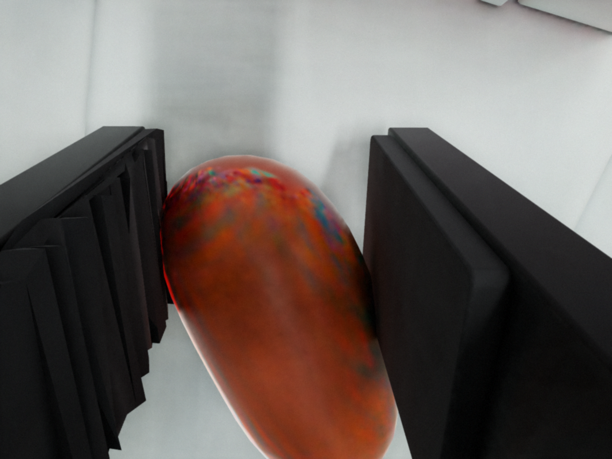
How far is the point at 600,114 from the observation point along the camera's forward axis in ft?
0.33

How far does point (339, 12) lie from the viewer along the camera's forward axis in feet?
0.32

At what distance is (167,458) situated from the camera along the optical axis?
0.423 ft

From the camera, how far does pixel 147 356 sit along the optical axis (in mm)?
65

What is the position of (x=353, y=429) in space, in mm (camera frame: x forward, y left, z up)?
(70, -7, -29)

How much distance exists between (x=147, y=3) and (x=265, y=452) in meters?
0.09

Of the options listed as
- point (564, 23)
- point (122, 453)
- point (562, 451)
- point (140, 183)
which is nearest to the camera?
point (562, 451)

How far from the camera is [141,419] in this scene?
12.6cm

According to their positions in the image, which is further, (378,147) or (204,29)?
(204,29)

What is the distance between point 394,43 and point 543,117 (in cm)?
3.4

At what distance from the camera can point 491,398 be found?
3.9 centimetres

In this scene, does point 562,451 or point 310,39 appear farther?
point 310,39

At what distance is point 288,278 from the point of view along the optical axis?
0.212 ft

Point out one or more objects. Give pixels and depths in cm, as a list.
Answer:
- orange trinket [250,231]: 6.5 cm

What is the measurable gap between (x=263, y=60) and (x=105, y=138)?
45mm

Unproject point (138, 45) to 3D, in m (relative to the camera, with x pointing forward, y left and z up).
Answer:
(0.102, 0.035, 0.039)

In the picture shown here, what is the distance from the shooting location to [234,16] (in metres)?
0.10

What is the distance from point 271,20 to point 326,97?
19 millimetres
